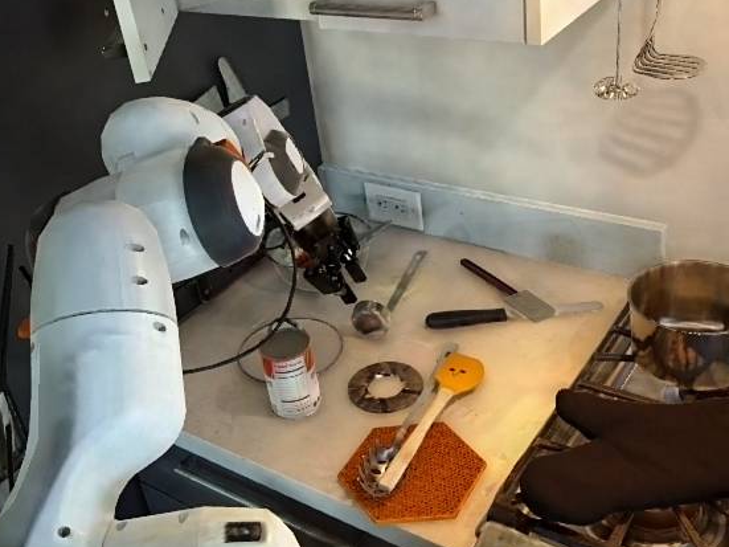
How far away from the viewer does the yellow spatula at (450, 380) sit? The camera is separated from the yellow spatula at (450, 380) by 128.0 centimeters.
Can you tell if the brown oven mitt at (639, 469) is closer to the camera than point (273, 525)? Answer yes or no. no
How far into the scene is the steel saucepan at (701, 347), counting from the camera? In camera coordinates, the steel saucepan at (701, 347) has a depth of 111.9 centimeters.
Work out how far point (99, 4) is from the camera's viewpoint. The photo places point (99, 4) at a depth of 125.5 centimeters.
